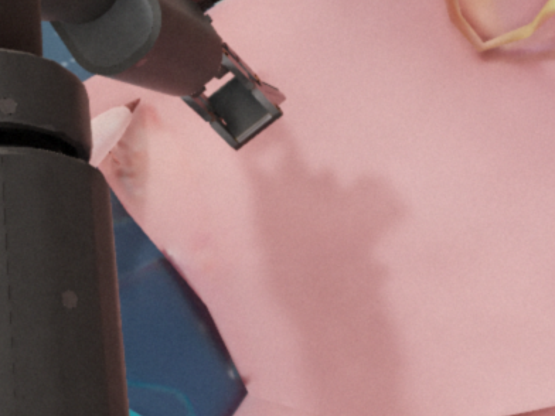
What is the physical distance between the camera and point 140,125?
698mm

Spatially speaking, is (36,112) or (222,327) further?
(222,327)

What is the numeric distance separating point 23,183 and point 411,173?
1.528 ft

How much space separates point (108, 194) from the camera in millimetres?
264

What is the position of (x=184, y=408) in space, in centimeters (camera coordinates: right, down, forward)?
(-5.8, 12.6, 67.2)

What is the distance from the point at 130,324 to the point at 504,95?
0.283 m

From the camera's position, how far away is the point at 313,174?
68.9 cm

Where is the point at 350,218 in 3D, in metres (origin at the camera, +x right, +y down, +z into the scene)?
(0.047, 0.007, 0.683)

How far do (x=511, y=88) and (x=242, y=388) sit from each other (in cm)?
26.1

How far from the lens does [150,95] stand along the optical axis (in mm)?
701

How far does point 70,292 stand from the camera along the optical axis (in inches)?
9.36

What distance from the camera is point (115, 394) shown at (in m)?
0.242

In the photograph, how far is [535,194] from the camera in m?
0.671

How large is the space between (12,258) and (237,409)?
1.486ft

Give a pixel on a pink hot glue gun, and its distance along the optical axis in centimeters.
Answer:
(104, 140), 64.8 centimeters

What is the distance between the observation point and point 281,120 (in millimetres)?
695

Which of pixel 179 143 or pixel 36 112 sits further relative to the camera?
pixel 179 143
